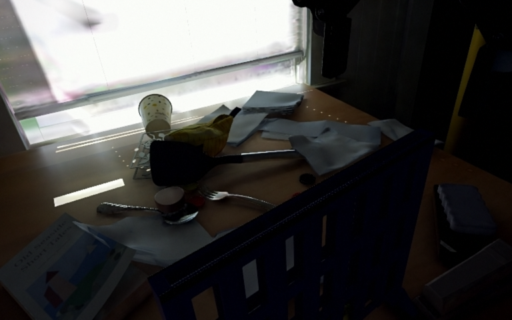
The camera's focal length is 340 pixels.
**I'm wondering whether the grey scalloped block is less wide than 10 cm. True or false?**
True.

